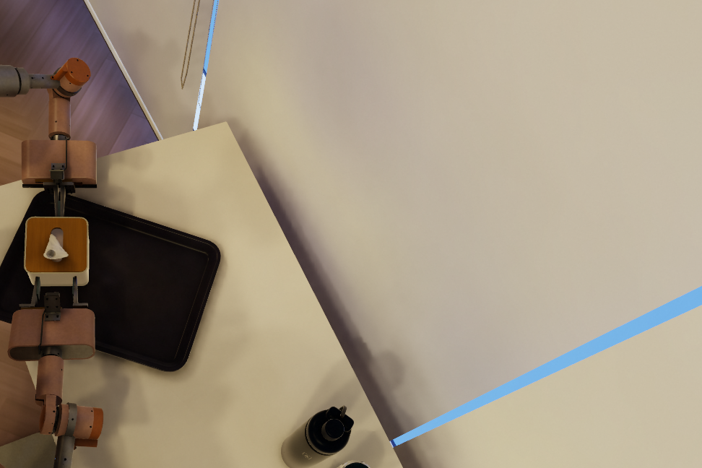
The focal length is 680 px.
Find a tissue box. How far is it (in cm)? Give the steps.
Position in the image: (53, 258)
Edges: (56, 216), (56, 285)
Span in the image = 285 - 216 = 69 px
Physical span ≈ 13.7 cm
Depth = focal length × physical span / span in the image = 680 × 13.7 / 69 = 135.0 cm
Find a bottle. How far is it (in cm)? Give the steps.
Position in the image: (298, 453)
Edges: (293, 431), (314, 465)
Span in the image = √((314 - 293)² + (465 - 431)²) = 40 px
Physical span ≈ 7.3 cm
Depth = focal length × physical span / span in the image = 680 × 7.3 / 40 = 124.1 cm
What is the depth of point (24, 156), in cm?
135.3
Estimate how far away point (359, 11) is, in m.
1.104
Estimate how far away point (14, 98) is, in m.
2.429
